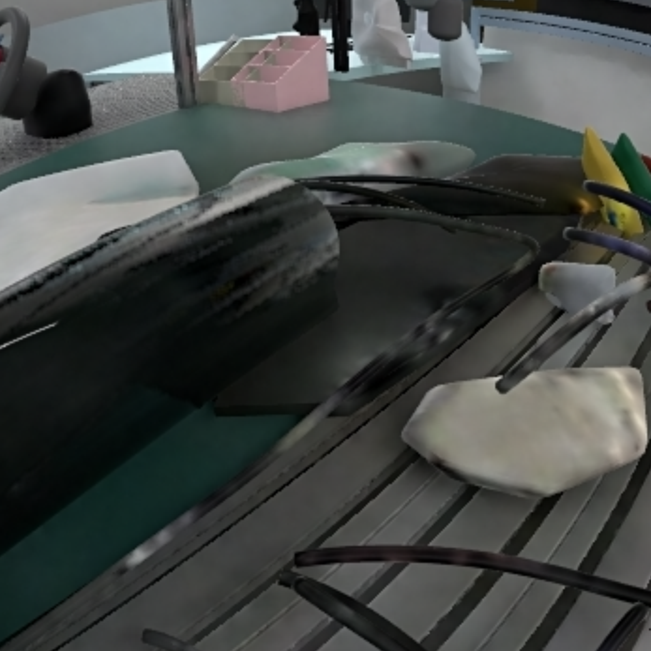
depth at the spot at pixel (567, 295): 11.6 inches
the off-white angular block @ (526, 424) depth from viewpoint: 7.6 inches
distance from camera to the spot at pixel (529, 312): 11.6 inches
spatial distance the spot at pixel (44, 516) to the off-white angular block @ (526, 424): 7.5 inches
